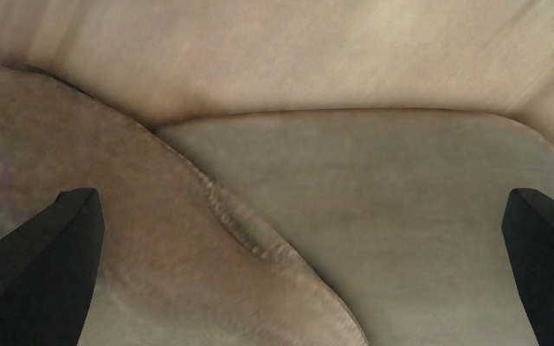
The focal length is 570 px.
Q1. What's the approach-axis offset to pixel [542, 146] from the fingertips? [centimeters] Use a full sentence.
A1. To be level with pixel [542, 146], the gripper must still advance 4.9 cm.

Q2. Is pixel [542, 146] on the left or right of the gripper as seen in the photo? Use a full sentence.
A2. To reach pixel [542, 146], the hand has to go right.

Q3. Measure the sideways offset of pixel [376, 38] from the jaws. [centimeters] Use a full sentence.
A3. The left/right gap between the gripper fingers and pixel [376, 38] measures 2.2 cm right.

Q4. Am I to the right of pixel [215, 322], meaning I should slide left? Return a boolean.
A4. true

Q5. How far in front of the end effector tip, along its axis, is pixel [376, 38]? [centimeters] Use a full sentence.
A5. To be level with pixel [376, 38], the gripper must still advance 6.1 cm.

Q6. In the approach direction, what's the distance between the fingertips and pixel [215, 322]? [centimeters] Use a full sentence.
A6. Along the tool axis, pixel [215, 322] sits beyond the tool tip by 0.6 cm.

